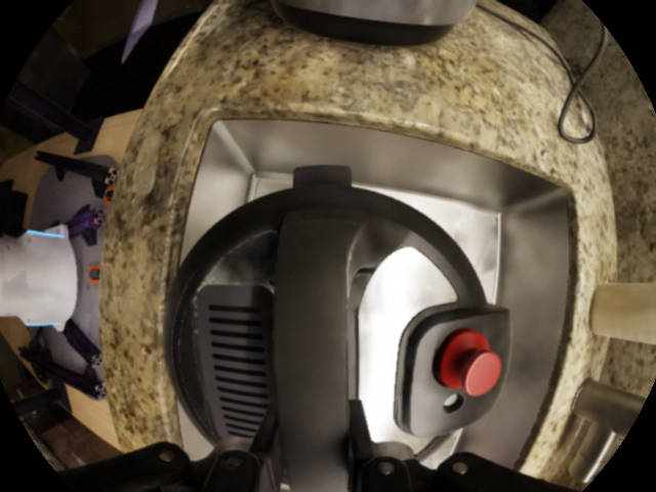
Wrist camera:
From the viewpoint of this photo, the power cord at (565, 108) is 5.8 in away.
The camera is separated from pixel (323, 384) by 2.6 in.
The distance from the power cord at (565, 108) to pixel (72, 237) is 29.4 in.
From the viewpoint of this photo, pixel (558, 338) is 6.8 in away.
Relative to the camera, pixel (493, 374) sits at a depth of 3.2 in.
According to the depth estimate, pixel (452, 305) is 4.6 in from the camera.
